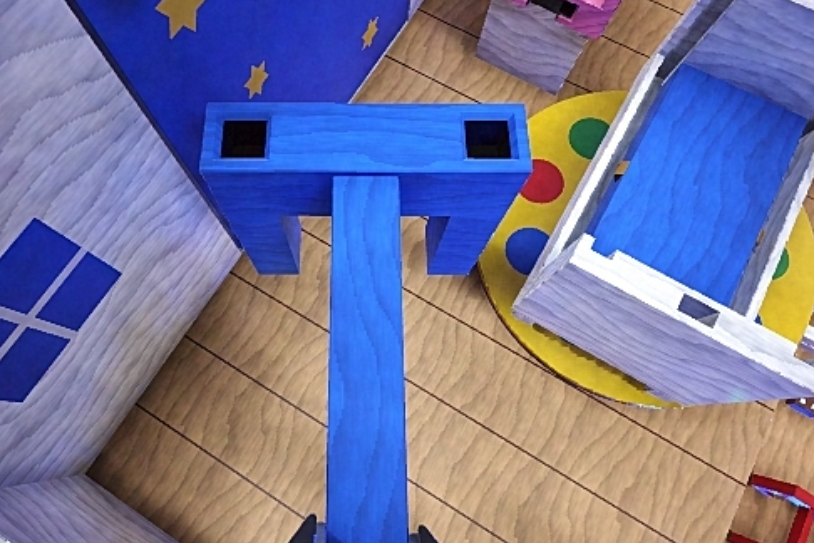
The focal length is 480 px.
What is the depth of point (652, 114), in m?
0.172
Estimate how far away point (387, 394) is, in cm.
8.8
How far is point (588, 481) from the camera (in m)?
0.170
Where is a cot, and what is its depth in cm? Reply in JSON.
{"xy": [788, 72], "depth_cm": 15.8}
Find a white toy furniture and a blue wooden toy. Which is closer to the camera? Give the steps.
White toy furniture: pixel (546, 42), depth ≈ 19.0 cm
Blue wooden toy: pixel (464, 191), depth ≈ 10.7 cm
Compare the depths: 10.7 < 19.0
Answer: blue wooden toy
